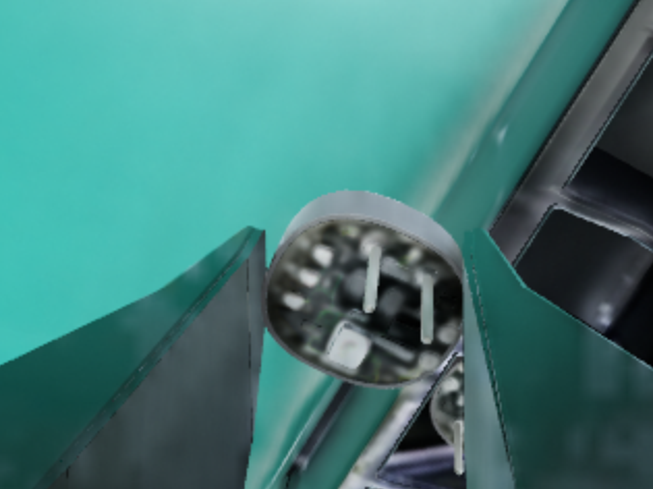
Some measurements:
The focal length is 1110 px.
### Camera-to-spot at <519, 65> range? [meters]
0.211

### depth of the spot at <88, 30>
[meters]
0.217

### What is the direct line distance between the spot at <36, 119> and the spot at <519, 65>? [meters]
0.096

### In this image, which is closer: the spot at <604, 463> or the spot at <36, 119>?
spot at <604, 463>

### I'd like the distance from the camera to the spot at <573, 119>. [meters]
0.174

